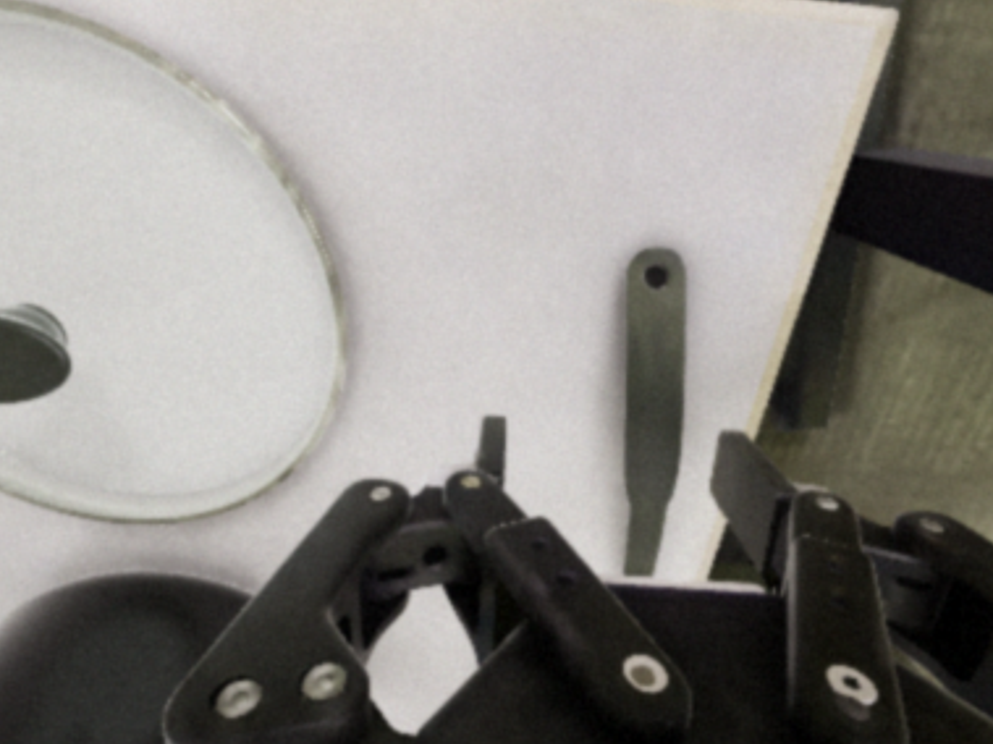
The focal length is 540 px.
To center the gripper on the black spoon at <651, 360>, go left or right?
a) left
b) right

b) right

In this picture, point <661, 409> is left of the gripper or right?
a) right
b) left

a) right

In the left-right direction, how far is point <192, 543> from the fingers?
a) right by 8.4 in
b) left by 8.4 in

b) left by 8.4 in

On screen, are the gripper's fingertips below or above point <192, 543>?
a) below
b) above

b) above

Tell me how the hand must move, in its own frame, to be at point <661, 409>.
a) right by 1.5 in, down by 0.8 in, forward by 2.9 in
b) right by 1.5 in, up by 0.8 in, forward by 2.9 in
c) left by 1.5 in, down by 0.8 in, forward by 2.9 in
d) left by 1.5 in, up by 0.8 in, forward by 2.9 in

a) right by 1.5 in, down by 0.8 in, forward by 2.9 in

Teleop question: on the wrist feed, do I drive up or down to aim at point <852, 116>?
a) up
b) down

a) up

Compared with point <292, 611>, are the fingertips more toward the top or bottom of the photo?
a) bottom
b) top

b) top

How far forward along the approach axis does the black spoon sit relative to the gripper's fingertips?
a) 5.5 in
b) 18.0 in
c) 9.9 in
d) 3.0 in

d) 3.0 in

